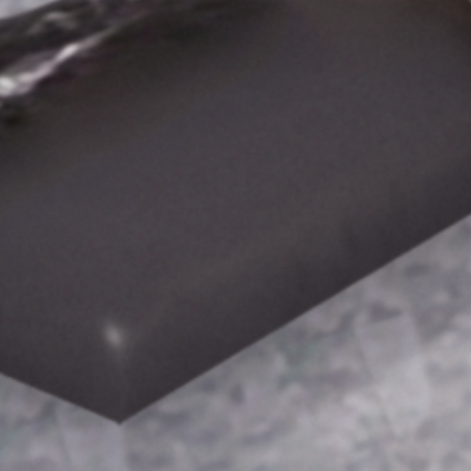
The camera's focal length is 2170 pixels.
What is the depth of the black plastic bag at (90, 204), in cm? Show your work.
Real size ≈ 14.9 cm
Edges: (34, 7), (149, 406)
Size in the image = √((149 − 34)² + (406 − 7)²) = 415 px
Distance = focal length × real size / size in the image = 2170 × 14.9 / 415 = 77.9 cm
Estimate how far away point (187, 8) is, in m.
0.766
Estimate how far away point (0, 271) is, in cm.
71.3
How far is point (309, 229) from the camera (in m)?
0.727
